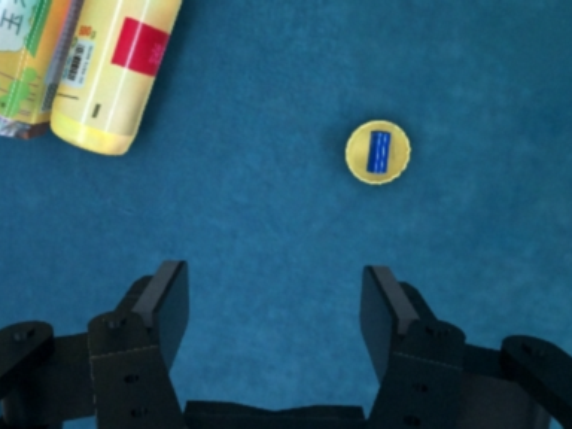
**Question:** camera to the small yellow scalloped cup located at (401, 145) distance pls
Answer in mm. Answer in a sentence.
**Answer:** By my estimate, the small yellow scalloped cup located at (401, 145) is 375 millimetres from the camera.

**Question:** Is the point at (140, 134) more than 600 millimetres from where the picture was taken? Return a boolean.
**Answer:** False

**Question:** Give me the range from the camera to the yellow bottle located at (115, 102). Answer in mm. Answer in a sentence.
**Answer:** The yellow bottle located at (115, 102) is at a depth of 324 millimetres.

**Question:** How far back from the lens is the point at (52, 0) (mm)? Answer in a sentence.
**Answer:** The point at (52, 0) has a depth from the camera of 304 millimetres.

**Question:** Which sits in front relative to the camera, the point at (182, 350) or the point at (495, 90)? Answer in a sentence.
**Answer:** Of the point at (182, 350) and the point at (495, 90), the lower depth value goes to the point at (495, 90).

